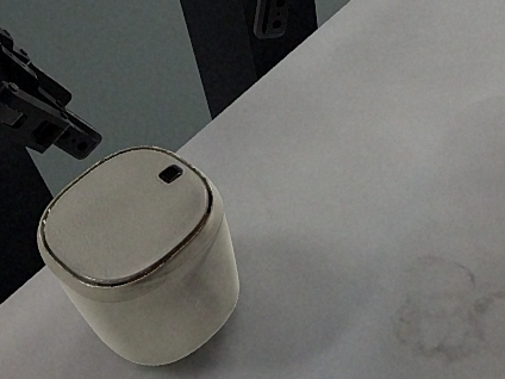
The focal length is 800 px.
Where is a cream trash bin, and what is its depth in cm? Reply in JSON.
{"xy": [124, 262], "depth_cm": 58.1}
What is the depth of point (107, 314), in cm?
59.6
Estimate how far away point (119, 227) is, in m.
0.600
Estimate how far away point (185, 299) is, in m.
0.613
